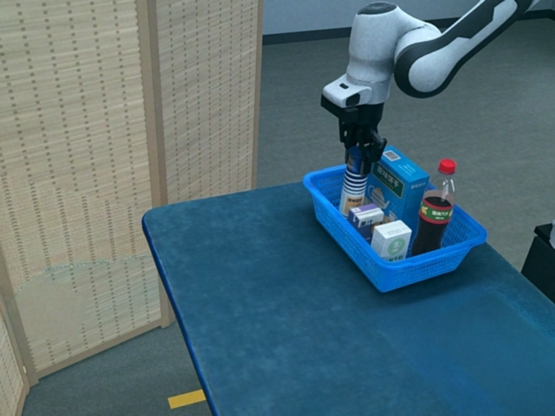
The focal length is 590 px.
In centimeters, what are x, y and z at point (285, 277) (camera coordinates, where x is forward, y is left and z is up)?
(121.3, -1.7, -14.1)

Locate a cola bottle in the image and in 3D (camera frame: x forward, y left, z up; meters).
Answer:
[434, 200], at (1.161, -0.307, 0.014)

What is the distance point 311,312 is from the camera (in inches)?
44.66

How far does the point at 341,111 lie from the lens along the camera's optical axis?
44.81 inches

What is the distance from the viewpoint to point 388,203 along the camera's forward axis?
51.51 inches

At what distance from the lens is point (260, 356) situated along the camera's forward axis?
104.1 centimetres

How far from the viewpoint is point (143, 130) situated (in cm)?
168.1

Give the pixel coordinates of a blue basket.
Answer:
(477, 237)

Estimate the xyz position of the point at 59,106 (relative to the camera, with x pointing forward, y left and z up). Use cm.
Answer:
(149.7, 55.0, 25.5)

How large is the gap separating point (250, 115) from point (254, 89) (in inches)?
3.70

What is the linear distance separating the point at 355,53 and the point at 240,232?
465 mm

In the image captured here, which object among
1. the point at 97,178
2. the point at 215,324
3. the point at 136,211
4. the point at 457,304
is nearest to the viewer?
the point at 215,324

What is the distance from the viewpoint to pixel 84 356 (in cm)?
199.0

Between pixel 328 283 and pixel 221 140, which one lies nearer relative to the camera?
pixel 328 283

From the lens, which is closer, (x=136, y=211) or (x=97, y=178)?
(x=97, y=178)

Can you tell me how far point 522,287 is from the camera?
4.032 ft

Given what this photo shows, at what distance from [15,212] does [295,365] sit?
0.942 metres

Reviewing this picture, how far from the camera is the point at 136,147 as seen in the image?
1.698 m

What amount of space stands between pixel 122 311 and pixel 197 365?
41.15 inches
